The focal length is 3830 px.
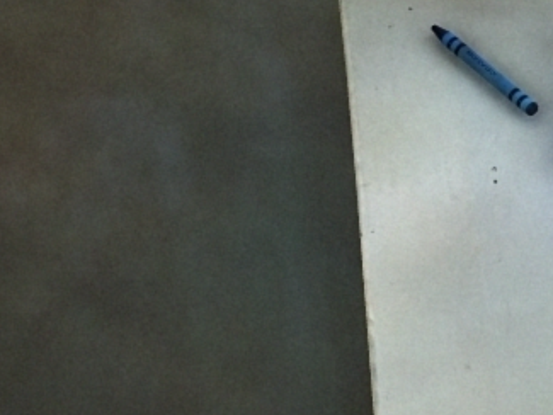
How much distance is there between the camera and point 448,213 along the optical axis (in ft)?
6.30

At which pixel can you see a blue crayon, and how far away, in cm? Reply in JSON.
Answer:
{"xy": [492, 75], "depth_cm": 197.8}

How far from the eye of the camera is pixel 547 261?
74.35 inches

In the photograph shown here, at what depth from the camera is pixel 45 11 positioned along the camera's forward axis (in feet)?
8.99

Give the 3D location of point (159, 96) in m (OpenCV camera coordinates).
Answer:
(-0.086, -0.081, 2.799)

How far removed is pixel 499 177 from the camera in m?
1.94

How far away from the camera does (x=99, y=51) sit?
2.77 meters

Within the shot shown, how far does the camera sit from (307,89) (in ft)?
9.19

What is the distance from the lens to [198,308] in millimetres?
2947

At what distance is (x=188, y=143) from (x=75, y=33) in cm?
13.5

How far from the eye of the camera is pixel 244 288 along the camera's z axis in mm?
2934

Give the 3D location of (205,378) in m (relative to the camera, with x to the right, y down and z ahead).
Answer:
(-0.056, 0.133, 2.998)
